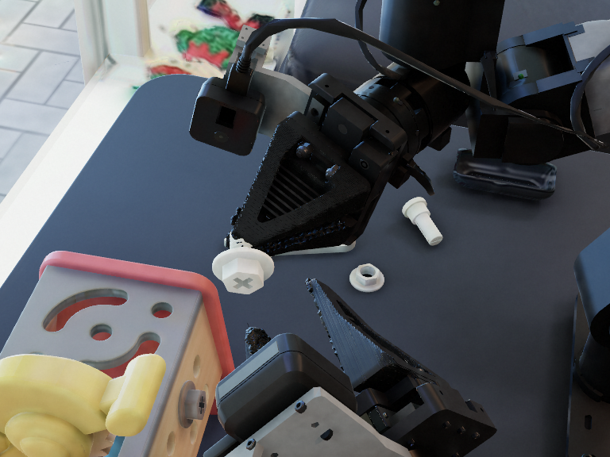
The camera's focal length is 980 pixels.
depth of the white toy nut at 359,281 (cm): 95
deeper object, the grey toy bolt at 196,408 vs the white toy bolt at 231,267: grey toy bolt
pixel 42,419 camera range (cm): 51
nearest to cam (pixel 31,267|pixel 23,443): pixel 23,443
viewer distance to pixel 187,174 (cm): 107
point-to-point distance the white toy nut at 359,281–the grey toy bolt at 196,408 (cm): 30
pixel 183,419 observed depth (cm): 69
pixel 70,263 depth (from camera) (cm): 74
